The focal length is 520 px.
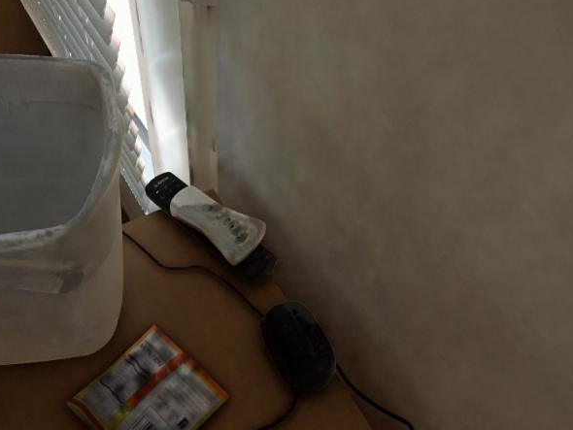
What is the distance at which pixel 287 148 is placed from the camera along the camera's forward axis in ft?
1.940

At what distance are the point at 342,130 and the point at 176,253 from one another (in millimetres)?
314

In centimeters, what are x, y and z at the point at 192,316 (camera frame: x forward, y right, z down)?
(64.0, -11.5, 12.5)

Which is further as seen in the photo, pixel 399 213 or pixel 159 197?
pixel 159 197

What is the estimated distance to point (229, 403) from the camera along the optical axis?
585 millimetres

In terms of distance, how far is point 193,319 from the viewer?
2.093ft

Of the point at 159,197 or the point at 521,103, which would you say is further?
the point at 159,197

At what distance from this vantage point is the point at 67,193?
0.572 m

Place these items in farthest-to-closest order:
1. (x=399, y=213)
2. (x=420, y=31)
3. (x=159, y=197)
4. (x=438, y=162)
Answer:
(x=159, y=197), (x=399, y=213), (x=438, y=162), (x=420, y=31)

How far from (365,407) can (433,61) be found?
51.1 cm

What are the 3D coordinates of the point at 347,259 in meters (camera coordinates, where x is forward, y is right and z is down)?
(0.582, 0.067, 0.050)

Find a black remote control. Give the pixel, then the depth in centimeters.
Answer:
[168,182], 72.8 centimeters

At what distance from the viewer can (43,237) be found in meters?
0.345

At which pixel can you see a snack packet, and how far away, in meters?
(128,409), 0.553 meters

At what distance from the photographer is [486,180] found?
36.1cm

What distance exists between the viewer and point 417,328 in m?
0.518

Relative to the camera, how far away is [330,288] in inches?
25.60

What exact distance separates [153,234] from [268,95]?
10.17 inches

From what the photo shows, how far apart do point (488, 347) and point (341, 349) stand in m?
0.291
